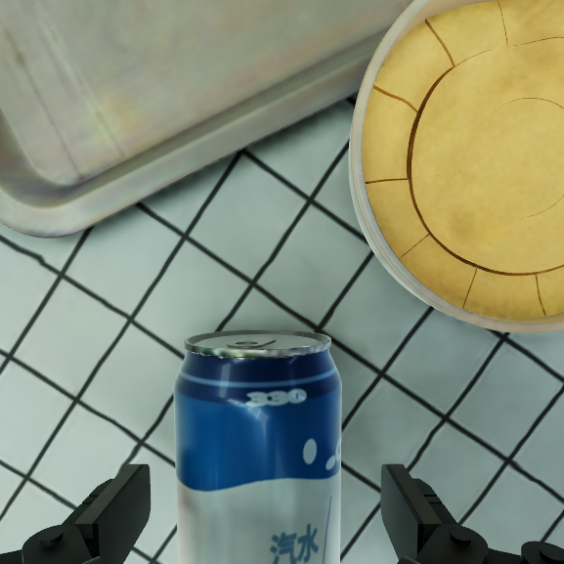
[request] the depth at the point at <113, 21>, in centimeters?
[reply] The camera is 17.2 centimeters from the point at <113, 21>.
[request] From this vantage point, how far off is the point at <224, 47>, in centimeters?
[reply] Estimated at 17.1 centimeters.
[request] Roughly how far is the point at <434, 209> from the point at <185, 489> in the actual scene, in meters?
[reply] Around 0.129 meters.
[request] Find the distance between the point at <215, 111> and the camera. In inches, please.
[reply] It's 6.7 inches away.
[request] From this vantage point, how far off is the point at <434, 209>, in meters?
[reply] Approximately 0.133 meters.
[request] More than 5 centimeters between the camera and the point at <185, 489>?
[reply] yes
